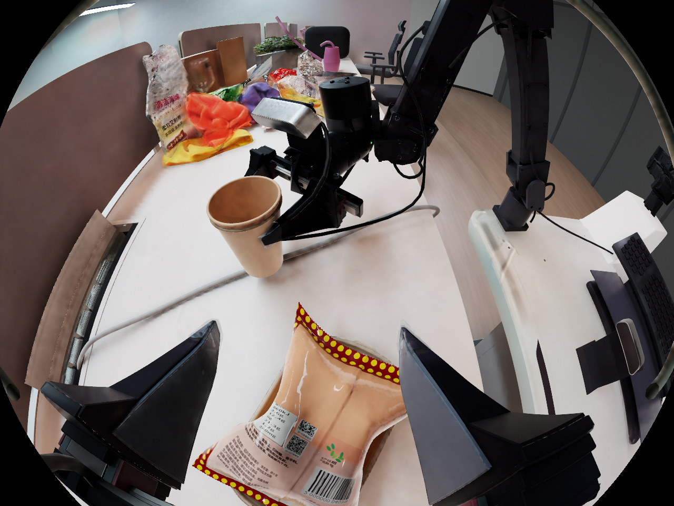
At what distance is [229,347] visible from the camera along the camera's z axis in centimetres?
25.9

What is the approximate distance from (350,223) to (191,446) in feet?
1.149

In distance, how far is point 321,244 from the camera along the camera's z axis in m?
0.348

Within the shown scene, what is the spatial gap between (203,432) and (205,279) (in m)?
0.203

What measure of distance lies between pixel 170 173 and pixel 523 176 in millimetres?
717

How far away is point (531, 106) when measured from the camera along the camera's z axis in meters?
0.206

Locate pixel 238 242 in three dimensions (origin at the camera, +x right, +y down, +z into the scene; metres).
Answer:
(-0.095, -0.010, 0.225)

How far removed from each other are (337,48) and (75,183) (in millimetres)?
1310

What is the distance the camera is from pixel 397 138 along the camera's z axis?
0.911 feet

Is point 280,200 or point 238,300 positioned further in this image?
point 238,300

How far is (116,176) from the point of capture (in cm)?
41.0

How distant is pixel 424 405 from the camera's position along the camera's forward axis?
2.74 inches

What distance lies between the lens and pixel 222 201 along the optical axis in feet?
0.801

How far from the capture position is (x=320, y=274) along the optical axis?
32.6 cm

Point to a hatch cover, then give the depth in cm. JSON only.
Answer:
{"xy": [92, 250], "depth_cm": 31.9}

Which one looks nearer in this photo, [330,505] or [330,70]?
[330,505]

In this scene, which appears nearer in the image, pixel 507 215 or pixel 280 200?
pixel 280 200

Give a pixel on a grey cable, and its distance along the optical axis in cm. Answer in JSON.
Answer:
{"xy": [198, 291], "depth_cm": 29.5}

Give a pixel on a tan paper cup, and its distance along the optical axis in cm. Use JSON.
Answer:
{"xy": [247, 237], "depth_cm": 22.0}

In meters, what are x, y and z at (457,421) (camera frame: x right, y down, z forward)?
(0.032, 0.045, 0.050)
